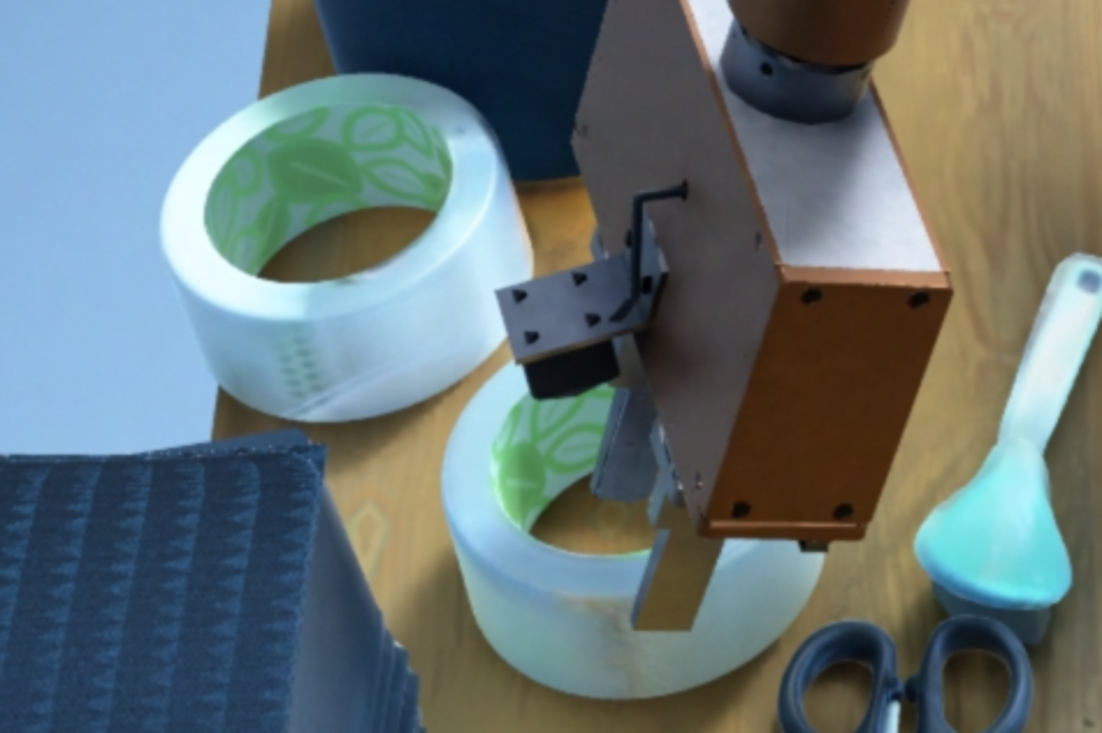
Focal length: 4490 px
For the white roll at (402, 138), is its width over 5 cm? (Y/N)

Y

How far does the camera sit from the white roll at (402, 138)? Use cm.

137 cm

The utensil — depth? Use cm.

121 cm

